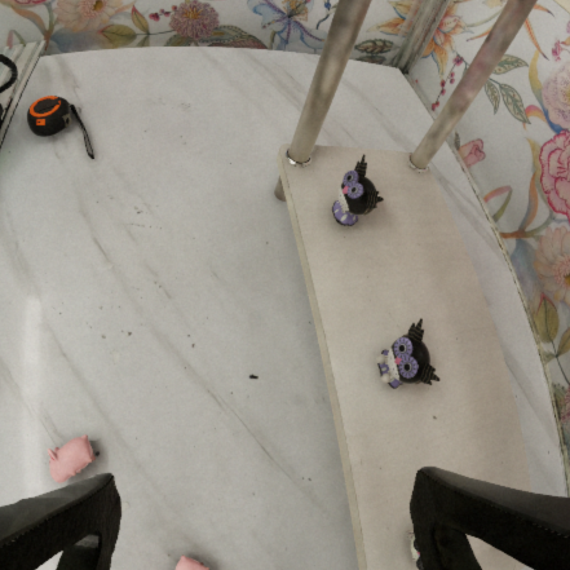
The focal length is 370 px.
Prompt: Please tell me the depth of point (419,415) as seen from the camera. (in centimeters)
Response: Close to 29.1 cm.

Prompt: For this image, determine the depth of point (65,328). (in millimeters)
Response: Close to 306 mm.

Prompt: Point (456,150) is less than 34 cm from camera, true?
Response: no

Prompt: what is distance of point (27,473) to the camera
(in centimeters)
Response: 24.3 cm from the camera.

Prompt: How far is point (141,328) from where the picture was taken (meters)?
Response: Point (141,328) sits about 0.327 m away.

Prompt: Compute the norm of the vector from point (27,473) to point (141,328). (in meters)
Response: About 0.180 m, straight-line.

